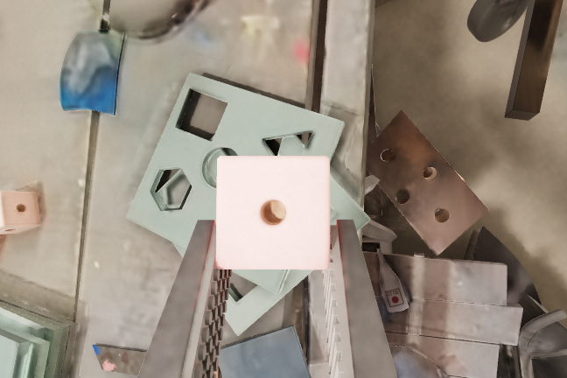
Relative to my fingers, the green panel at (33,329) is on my left.
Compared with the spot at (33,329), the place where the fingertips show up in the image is higher.
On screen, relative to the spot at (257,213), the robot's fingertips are lower.
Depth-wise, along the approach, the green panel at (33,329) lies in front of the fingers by 6.7 centimetres.
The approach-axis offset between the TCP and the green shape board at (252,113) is 15.1 centimetres.
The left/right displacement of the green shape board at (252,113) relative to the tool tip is 2.3 centimetres left.
